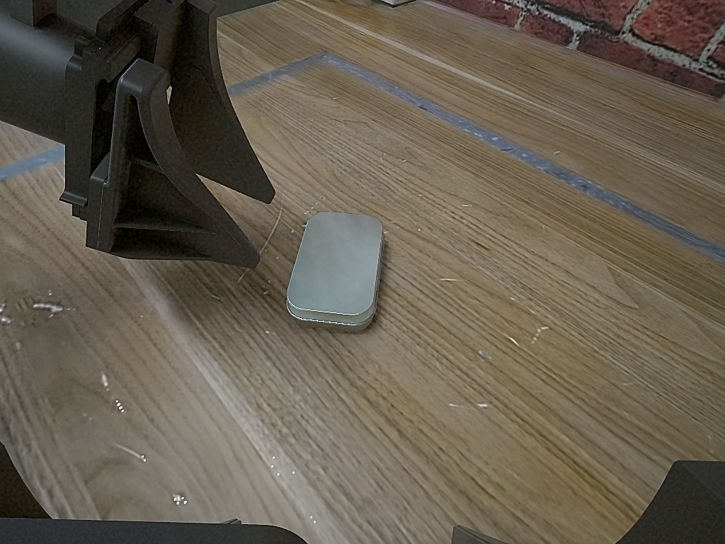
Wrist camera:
Query: Tell me the distance between the camera and the point at <317, 497>.
Result: Roughly 21.2 cm
Query: Tell me the distance between the camera and the small tin can at <335, 295>.
Result: Roughly 26.7 cm
Query: Tell me the distance between the camera and the point at <180, 414>.
Result: Roughly 23.9 cm
Query: Tell me the distance between the camera and the point at <563, 353>.
Result: Roughly 26.6 cm
Query: Tell me the distance between the camera and the point at <592, 105>.
Result: Roughly 46.9 cm
Query: Tell me the distance between the camera and the point at <105, 539>.
Result: Roughly 3.5 cm
Query: Find the distance between the point at <88, 264> and the camera.
Result: Roughly 31.0 cm
